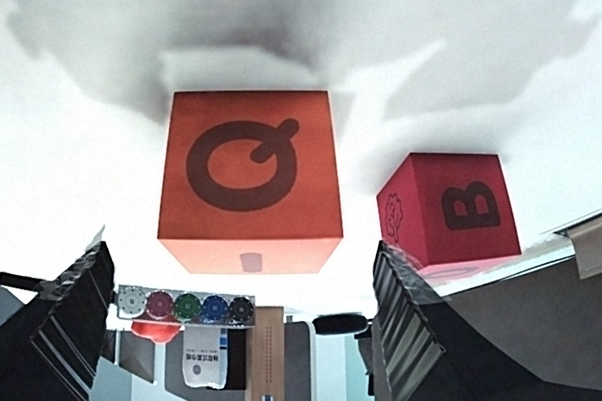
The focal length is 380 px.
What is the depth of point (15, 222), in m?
0.256
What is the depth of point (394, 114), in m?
0.132
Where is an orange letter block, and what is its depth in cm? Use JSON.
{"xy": [218, 200], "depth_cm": 10.2}
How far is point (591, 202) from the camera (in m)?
0.234
